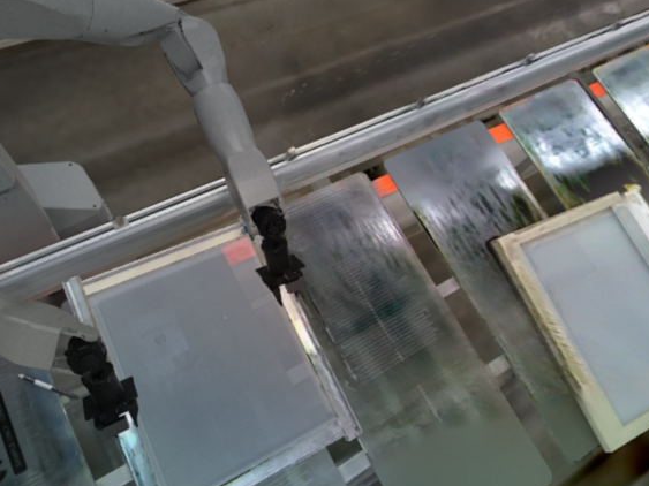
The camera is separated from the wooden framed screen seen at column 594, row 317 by 1.4 meters.
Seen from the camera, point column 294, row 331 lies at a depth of 1.2 meters.
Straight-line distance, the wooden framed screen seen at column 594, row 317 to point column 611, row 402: 0.2 meters.
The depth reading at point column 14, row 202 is 1.1 meters.
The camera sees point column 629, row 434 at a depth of 1.3 meters.
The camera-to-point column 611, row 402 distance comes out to 1.3 meters.
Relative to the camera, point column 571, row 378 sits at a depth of 1.3 meters.
